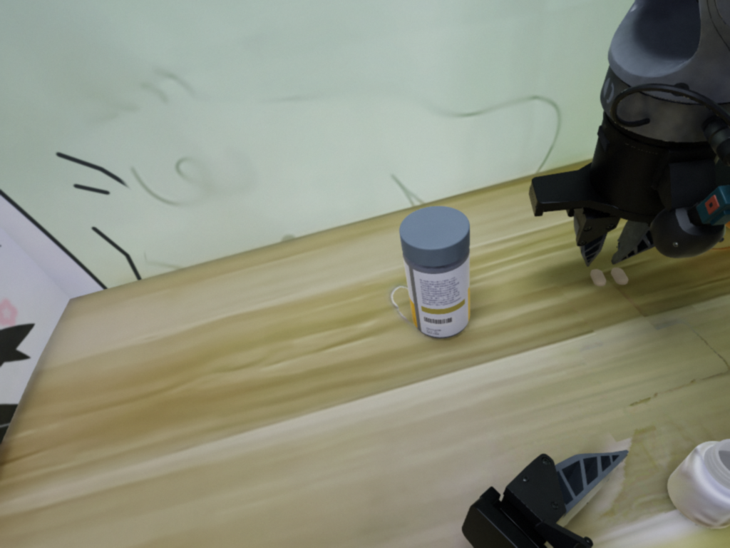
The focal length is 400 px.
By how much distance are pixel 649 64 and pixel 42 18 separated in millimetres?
412

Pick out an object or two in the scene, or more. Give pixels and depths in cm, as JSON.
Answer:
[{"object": "bottle", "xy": [436, 314], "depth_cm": 32.9}, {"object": "grey screw cap", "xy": [436, 244], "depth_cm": 28.3}]

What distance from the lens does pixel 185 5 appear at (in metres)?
0.32

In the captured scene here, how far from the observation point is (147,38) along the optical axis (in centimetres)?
32.8

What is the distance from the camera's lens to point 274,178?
1.444ft

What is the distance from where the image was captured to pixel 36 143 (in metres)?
0.37

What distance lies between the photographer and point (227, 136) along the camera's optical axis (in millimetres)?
398

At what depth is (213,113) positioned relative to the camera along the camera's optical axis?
14.96 inches

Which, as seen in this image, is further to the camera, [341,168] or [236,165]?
[341,168]

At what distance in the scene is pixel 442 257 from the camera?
0.938 ft

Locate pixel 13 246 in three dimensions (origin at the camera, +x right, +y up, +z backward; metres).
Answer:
(-0.371, 0.029, -0.425)

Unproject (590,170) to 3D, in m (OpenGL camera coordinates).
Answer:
(0.159, 0.073, -0.284)

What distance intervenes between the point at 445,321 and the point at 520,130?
0.26 meters

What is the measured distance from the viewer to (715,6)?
0.15 meters

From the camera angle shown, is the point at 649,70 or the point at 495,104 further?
the point at 495,104

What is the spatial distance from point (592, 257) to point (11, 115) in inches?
20.35

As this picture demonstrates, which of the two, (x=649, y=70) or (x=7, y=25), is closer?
(x=649, y=70)

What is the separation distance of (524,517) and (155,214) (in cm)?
43.2
